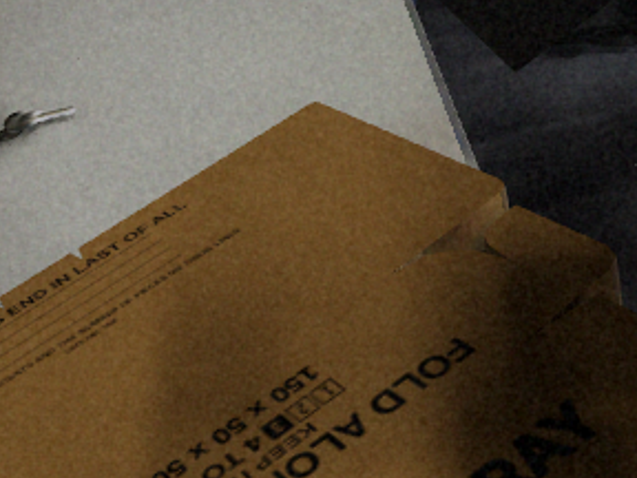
From where the camera stands, is pixel (25, 222) or pixel (166, 437) closer?
A) pixel (25, 222)
B) pixel (166, 437)
B
Figure out whether pixel (494, 107) or pixel (328, 304) is nearer the camera.
A) pixel (494, 107)
B) pixel (328, 304)
B
Please determine how far apart pixel (328, 304) and pixel (166, 437) are.
A) 63 millimetres
B) 113 millimetres
A
